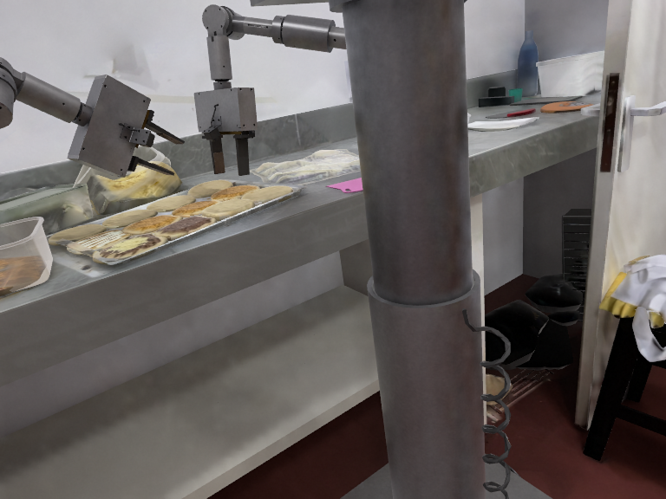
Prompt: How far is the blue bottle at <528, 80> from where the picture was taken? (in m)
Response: 1.993

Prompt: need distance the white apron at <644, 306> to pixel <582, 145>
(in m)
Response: 0.502

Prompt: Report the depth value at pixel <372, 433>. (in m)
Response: 1.548

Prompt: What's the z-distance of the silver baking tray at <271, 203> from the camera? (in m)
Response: 0.907

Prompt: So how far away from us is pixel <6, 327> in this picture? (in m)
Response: 0.615

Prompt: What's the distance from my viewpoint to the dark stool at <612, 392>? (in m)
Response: 1.253

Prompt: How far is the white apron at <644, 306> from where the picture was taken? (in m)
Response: 1.121

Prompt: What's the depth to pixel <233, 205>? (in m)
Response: 0.889

